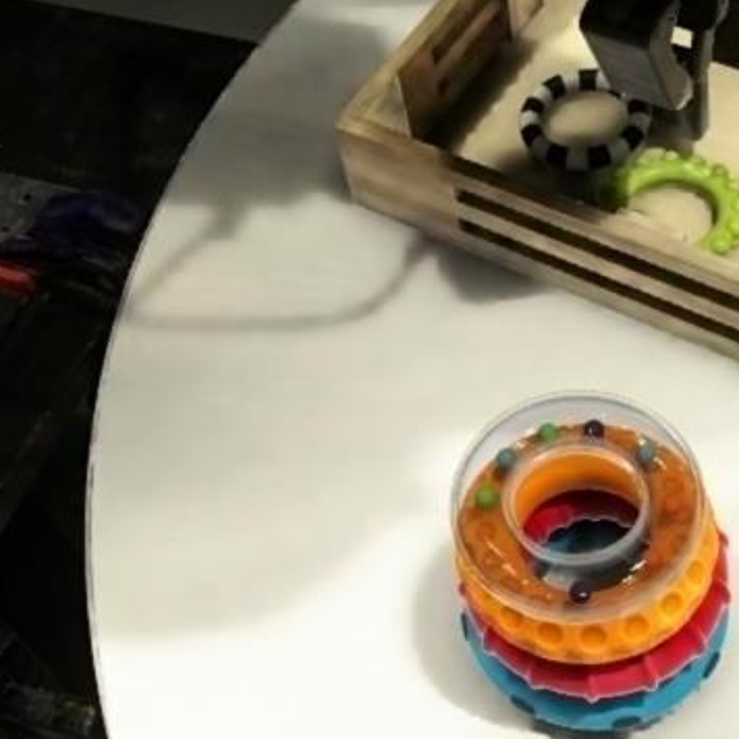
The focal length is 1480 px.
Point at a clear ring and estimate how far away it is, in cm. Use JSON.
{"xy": [526, 573], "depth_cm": 46.2}
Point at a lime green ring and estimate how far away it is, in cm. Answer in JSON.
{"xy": [619, 194], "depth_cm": 65.9}
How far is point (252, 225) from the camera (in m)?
0.700
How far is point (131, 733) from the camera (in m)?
0.560
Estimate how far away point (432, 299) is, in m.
0.658
